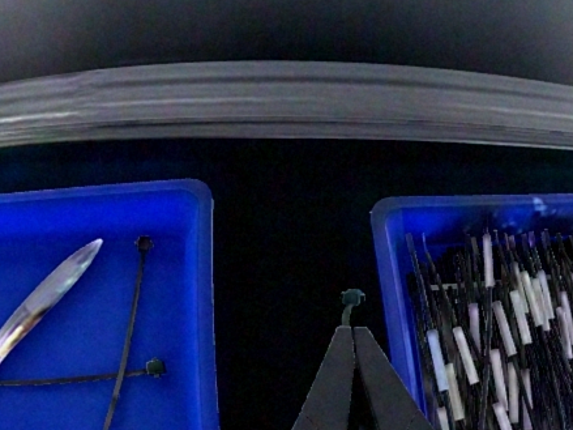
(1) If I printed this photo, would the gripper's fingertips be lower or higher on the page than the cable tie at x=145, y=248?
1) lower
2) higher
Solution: 1
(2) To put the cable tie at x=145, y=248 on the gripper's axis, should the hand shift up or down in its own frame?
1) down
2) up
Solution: 1
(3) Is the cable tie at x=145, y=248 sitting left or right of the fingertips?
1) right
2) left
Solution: 2
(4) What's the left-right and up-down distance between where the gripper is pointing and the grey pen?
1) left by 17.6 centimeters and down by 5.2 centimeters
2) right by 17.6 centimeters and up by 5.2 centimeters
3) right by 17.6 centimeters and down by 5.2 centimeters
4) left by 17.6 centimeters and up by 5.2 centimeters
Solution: 1
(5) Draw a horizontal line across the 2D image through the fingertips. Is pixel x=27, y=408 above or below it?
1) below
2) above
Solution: 1
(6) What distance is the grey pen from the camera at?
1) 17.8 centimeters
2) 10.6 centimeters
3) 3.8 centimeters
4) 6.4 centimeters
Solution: 1
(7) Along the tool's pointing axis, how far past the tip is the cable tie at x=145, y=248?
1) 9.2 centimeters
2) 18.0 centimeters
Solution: 1
